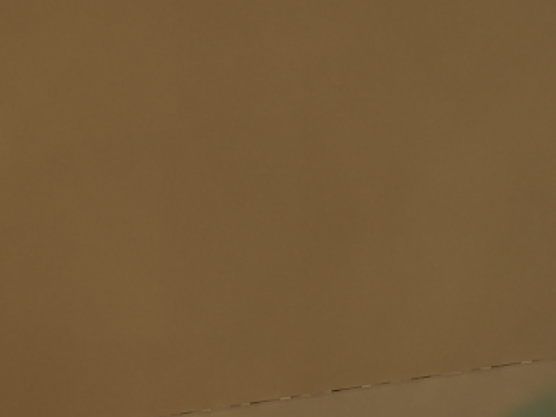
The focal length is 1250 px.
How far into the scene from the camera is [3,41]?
0.211 feet

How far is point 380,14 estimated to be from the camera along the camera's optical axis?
0.231ft

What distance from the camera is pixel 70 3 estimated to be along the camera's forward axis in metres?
0.064

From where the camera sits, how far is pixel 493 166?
0.078 metres

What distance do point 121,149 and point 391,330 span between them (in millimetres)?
23

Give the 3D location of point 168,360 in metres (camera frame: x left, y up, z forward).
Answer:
(0.007, -0.009, 0.077)

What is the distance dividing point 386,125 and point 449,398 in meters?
0.022

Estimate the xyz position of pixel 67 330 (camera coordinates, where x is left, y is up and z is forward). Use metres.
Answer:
(0.013, -0.007, 0.074)

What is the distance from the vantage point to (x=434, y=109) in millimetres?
74

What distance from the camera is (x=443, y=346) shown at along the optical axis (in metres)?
0.083

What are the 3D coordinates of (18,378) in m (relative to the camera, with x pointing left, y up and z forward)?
(0.016, -0.010, 0.074)

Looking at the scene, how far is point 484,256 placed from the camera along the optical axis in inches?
3.18

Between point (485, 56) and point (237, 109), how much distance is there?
1.5cm

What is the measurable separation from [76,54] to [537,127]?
0.095ft

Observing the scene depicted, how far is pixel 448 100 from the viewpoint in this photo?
74mm

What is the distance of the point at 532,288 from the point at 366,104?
19 mm

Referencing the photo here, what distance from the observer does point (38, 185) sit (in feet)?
0.225
